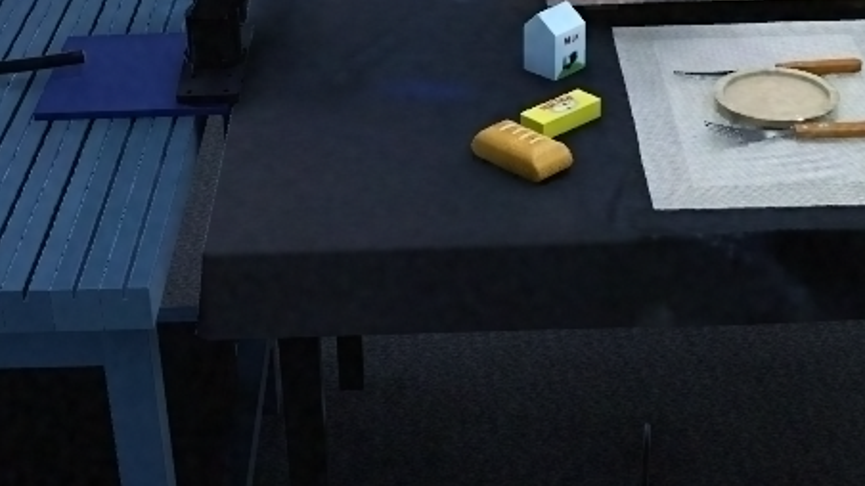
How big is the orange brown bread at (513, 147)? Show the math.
Physical size ≈ 9.6 cm
Edge pixels: (478, 132), (564, 170)
Size in the image = sqrt((564 - 478)^2 + (170 - 132)^2) = 94 px
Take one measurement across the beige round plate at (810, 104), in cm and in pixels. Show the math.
Physical size ≈ 13.0 cm
Edge pixels: (713, 97), (839, 97)
Size in the image = 839 - 713 = 126 px
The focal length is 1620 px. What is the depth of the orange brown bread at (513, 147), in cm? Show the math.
Depth = focal length * physical size / size in the image = 1620 * 9.6 / 94 = 165.4 cm
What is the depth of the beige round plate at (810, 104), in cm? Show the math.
Depth = focal length * physical size / size in the image = 1620 * 13.0 / 126 = 167.1 cm
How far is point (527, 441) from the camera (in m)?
2.54
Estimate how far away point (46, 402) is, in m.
2.21
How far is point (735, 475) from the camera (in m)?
2.45
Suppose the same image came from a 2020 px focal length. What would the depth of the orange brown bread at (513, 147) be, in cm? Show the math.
Depth = focal length * physical size / size in the image = 2020 * 9.6 / 94 = 206.3 cm
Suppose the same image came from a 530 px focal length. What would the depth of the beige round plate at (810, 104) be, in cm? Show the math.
Depth = focal length * physical size / size in the image = 530 * 13.0 / 126 = 54.7 cm
